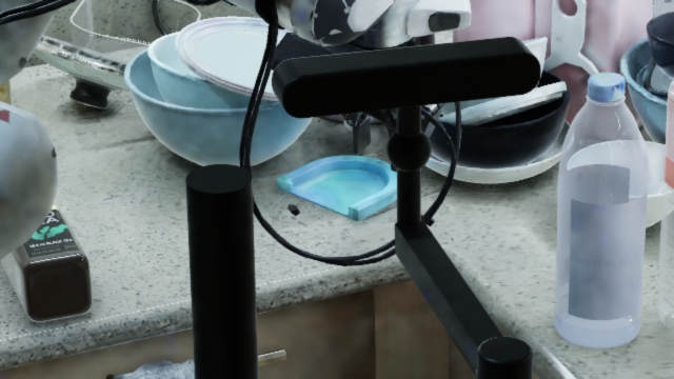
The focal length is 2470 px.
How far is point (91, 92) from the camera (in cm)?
271.7
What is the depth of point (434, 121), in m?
2.284
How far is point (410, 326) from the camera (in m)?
2.504
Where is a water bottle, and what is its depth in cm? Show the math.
Position in the image: (595, 162)
Endpoints: (557, 220), (645, 223)
Span in the image = √((645 - 557)² + (223 - 220)²) = 88 px
Actual span ≈ 7.9 cm
Depth = focal length × actual span / span in the image = 2470 × 7.9 / 88 = 221.7 cm
